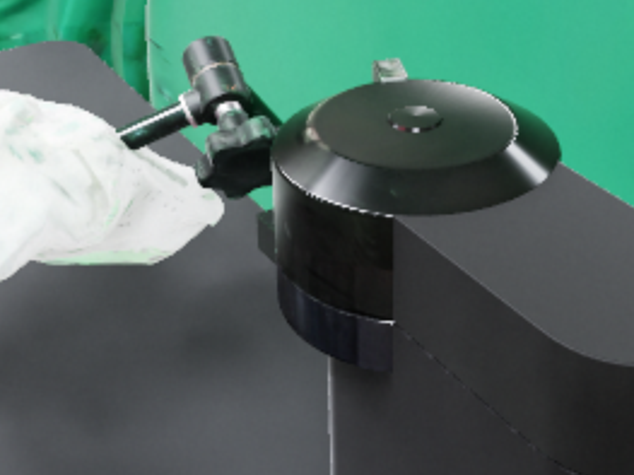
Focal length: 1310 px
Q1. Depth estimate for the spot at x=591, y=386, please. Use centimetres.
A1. around 53.2 centimetres

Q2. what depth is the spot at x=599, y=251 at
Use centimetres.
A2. around 59.0 centimetres

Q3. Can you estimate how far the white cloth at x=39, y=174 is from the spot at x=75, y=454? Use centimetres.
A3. around 19.8 centimetres

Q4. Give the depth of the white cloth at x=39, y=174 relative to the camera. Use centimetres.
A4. around 90.2 centimetres

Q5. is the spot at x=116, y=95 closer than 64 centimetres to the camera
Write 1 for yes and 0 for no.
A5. 0

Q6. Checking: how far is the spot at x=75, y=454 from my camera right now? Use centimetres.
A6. around 92.6 centimetres

